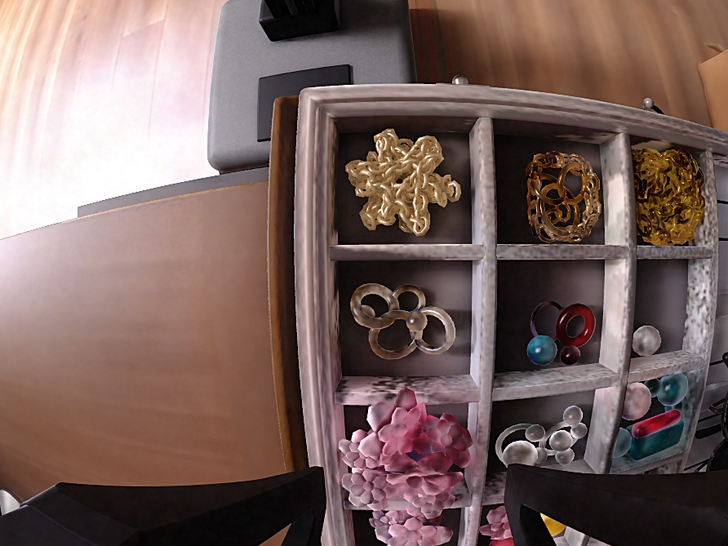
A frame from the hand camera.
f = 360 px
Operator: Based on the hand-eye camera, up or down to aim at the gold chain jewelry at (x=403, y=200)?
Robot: Up.
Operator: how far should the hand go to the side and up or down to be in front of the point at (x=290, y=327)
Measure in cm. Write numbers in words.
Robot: Left: four centimetres, up: four centimetres.
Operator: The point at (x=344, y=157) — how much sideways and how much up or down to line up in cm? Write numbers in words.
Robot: Left: two centimetres, up: ten centimetres.
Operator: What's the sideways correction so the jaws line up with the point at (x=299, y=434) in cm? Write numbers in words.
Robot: Left: four centimetres.
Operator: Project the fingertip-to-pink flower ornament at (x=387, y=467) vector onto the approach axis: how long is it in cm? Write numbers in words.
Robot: One centimetre.
